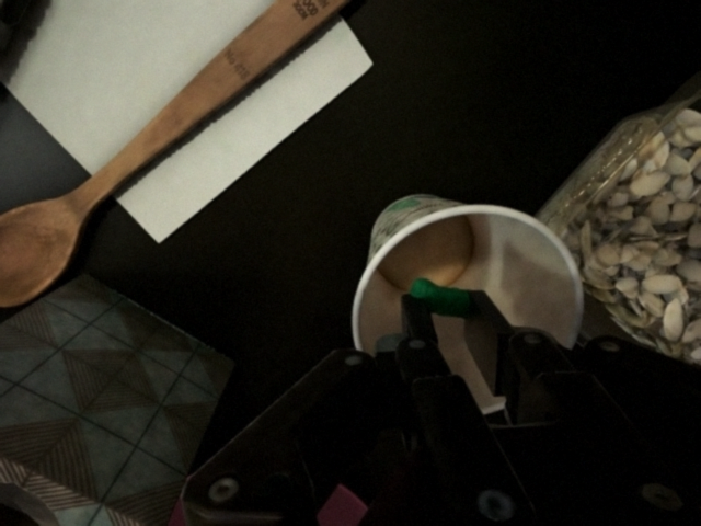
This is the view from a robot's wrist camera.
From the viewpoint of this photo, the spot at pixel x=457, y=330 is 233 mm away.
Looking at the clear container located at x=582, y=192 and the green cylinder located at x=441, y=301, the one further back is the clear container.
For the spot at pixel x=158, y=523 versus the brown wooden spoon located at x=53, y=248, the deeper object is the brown wooden spoon located at x=53, y=248.
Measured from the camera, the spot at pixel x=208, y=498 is 77 mm away.
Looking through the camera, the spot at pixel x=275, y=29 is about 227 mm away.
